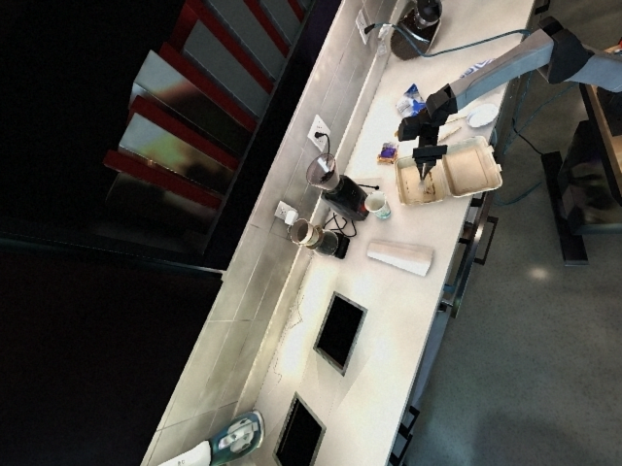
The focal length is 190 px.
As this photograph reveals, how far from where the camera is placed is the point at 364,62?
1.043 metres

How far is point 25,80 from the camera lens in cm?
36.4

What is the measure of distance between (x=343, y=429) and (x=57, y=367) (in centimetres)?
84.1

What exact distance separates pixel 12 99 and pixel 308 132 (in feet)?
2.562

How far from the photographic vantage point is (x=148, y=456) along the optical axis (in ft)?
2.231

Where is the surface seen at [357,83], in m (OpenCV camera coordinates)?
(0.249, -0.805, 1.036)

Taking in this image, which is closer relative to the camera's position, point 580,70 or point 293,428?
point 580,70

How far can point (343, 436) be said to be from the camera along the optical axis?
2.286 ft

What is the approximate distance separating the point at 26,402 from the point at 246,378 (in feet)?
2.786

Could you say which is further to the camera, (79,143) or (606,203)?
(606,203)

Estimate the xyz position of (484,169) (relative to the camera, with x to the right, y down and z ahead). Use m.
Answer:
(0.619, -0.227, 0.685)

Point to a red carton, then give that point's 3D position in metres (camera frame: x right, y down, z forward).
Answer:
[177, 63], at (-0.202, -0.256, 0.290)

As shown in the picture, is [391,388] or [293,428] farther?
[293,428]

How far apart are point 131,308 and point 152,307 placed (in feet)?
0.079

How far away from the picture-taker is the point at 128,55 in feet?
1.465

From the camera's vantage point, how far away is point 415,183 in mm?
804

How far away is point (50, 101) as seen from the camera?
387 millimetres

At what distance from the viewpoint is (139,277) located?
0.282 meters
